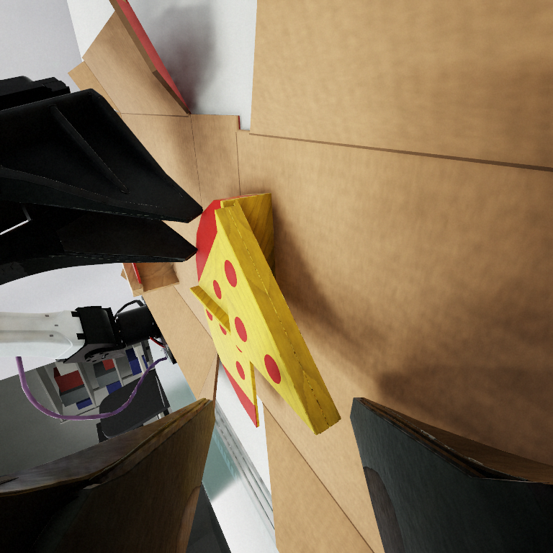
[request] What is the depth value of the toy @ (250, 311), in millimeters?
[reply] Approximately 124 millimeters.
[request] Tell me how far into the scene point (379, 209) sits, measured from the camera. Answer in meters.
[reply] Approximately 0.094 meters.
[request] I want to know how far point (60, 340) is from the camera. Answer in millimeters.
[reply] Approximately 448 millimeters.
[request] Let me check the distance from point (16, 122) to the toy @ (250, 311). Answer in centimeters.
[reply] Approximately 13.0 centimeters.
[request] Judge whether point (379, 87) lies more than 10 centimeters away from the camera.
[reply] No.
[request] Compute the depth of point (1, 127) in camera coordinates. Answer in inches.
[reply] Approximately 5.2 inches.
